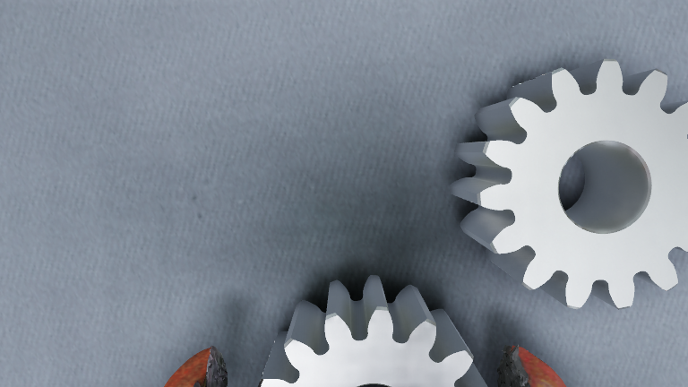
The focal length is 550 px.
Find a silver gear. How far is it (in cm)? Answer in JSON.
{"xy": [623, 192], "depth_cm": 10.0}
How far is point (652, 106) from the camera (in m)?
0.09
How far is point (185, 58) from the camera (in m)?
0.12
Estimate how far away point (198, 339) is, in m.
0.12
